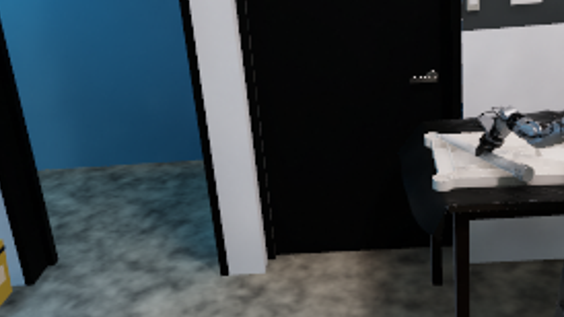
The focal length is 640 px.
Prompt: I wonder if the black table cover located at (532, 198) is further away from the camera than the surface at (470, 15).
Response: Nope.

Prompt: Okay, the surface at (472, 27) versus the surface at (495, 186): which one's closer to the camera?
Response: surface at (495, 186)

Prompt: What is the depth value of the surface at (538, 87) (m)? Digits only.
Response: 2.63

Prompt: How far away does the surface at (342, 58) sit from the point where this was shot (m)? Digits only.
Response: 2.79

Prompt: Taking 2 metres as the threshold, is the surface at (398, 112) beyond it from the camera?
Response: Yep.

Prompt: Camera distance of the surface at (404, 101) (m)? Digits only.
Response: 2.85

